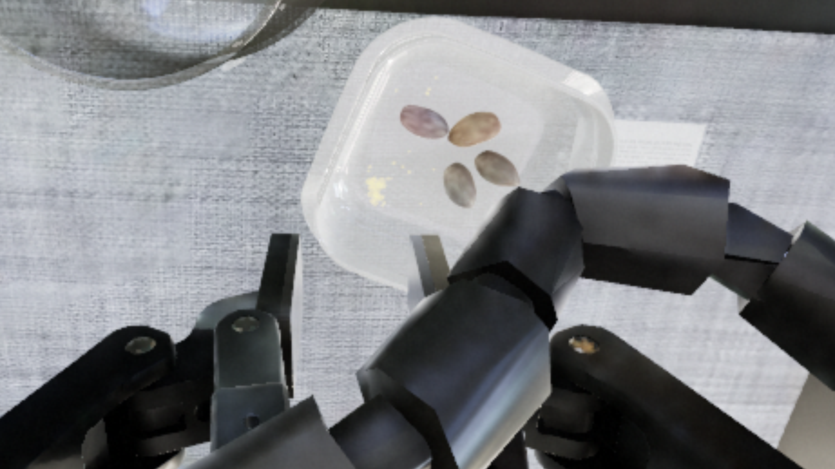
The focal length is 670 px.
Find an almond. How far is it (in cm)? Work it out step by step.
Location: (426, 125)
Endpoints: (400, 115), (448, 131)
Span in pixels = sqrt((448 - 400)**2 + (131 - 115)**2) = 51 px
Actual span ~ 1.8 cm
Depth = focal length * actual span / span in pixels = 670 * 1.8 / 51 = 23.6 cm
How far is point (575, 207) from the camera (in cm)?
6.0
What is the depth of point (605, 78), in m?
0.233
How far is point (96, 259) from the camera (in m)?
0.263
